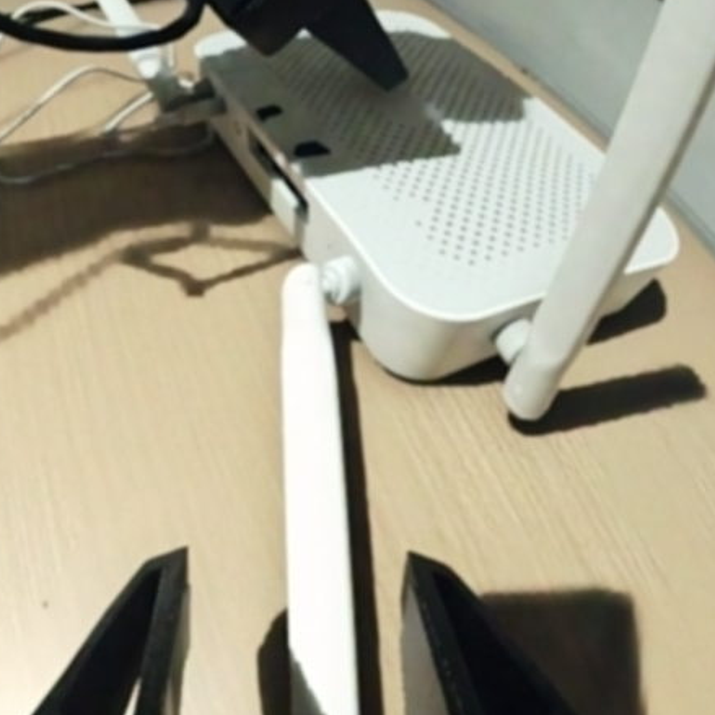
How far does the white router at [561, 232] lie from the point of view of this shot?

Approximately 0.20 m

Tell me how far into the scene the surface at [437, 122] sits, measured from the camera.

Approximately 0.23 m

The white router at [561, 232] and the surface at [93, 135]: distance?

Approximately 0.21 m

